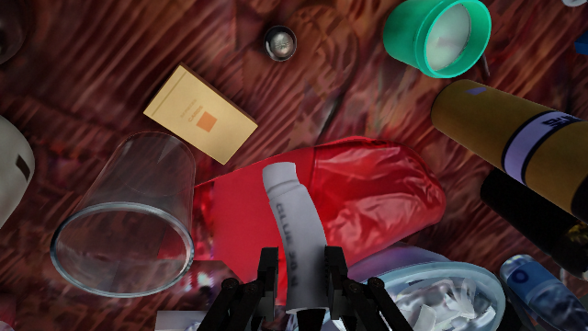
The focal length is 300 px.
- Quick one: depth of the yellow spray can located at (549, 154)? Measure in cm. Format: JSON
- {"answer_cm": 22.5}
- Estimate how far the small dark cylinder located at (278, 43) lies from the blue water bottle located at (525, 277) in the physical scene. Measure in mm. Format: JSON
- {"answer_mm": 586}
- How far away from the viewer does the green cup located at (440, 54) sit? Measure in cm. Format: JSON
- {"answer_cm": 26.4}
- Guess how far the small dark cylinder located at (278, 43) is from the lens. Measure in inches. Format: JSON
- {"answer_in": 10.3}
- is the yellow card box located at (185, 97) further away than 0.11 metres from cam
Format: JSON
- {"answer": true}
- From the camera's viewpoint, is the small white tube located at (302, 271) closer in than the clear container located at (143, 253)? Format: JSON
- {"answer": true}
